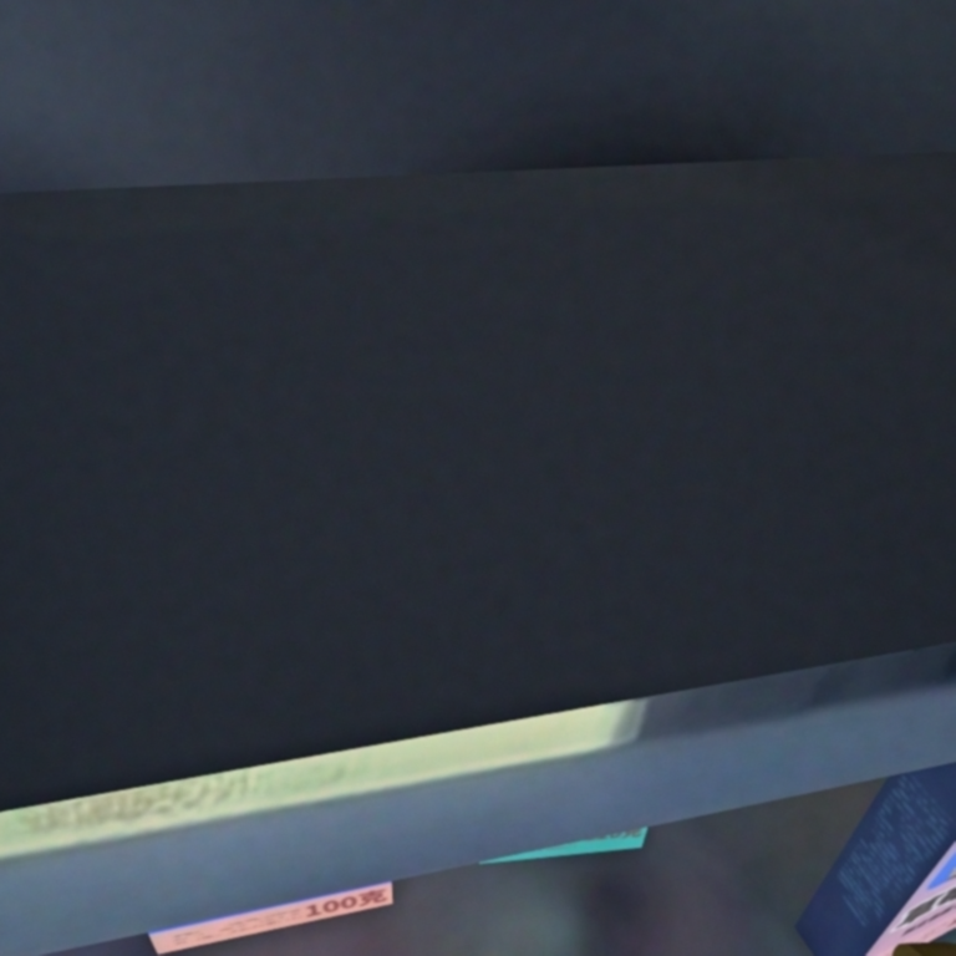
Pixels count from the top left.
[request] Work out how far left or right the point at (942, 834) is from the claw. Use a full sentence.
[reply] For the fingers to line up with the point at (942, 834), the hand should shift 150 mm to the right.
[request] In this image, is the point at (818, 923) less than 180 mm from the tips of the fingers? Write 1 for yes and 0 for no.
[reply] 0
[request] Tell me the along-axis distance from the gripper's tips to the point at (942, 834). Use a full sentence.
[reply] Counting only the direction the gripper points, the point at (942, 834) is ahead of the jaw tips by 159 mm.
[request] How far does the point at (915, 796) sit from the gripper fingertips? Reply in plain English.
[reply] Straight-line range from the fingertips to the point at (915, 796): 244 mm.
